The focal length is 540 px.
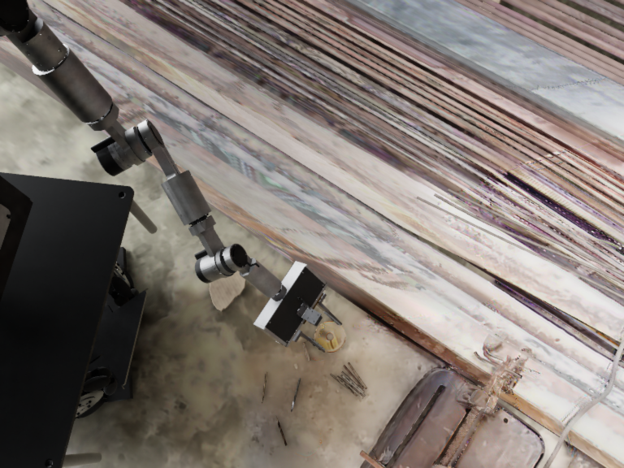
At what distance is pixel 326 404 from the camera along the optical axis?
1.183 m

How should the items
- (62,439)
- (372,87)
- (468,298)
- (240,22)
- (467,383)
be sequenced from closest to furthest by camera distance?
(62,439)
(467,383)
(468,298)
(372,87)
(240,22)

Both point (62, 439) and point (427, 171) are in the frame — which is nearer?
point (62, 439)

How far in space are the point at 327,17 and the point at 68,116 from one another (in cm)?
74.3

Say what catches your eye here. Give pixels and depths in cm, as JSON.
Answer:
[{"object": "yellow small disc", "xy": [322, 340], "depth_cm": 122.6}]

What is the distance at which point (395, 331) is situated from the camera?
1.199 metres

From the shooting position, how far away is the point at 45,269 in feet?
3.153

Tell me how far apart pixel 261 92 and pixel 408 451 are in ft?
2.996

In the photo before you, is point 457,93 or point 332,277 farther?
point 457,93

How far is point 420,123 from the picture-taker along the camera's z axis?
1374 millimetres

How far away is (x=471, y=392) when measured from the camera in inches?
43.47

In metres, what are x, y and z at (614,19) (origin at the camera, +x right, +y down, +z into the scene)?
(0.816, -0.579, 1.465)

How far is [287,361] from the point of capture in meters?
1.218

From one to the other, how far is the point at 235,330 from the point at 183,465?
30.3 centimetres

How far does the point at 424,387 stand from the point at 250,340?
15.57 inches

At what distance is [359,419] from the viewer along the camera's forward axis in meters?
1.170

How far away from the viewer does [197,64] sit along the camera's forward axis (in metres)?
1.418

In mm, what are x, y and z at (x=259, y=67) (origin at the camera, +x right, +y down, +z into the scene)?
(-139, -442, 1437)
